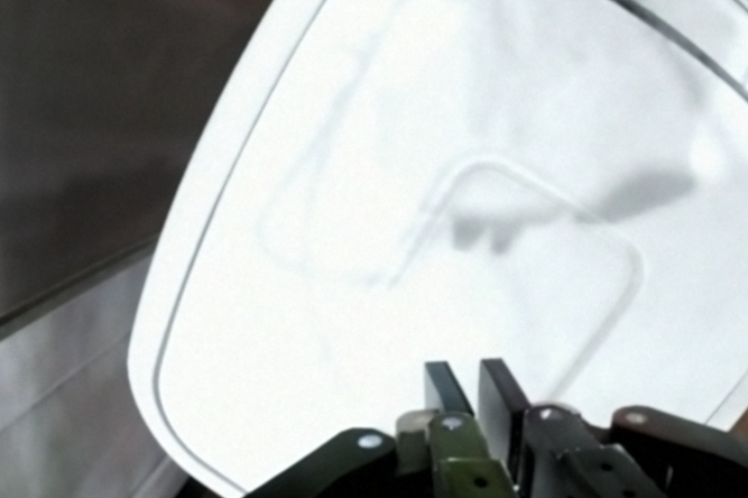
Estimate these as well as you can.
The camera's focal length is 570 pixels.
Q1. Which way is the surface at <652, 120>, left or right of the gripper jaws?
A1. right

Q2. Do I correct left or right to get aligned with the surface at <395, 65>?
A2. left

Q3. From the tips of the fingers, how far forward along the approach axis is the surface at <652, 120>? Measure in centimetres. No need to be exact. Digits only.
A3. 6

Q4. Tool tip moves 4.4 centimeters along its heading. Still short of the surface at <395, 65> afterwards? Reply YES or NO.
A4. YES

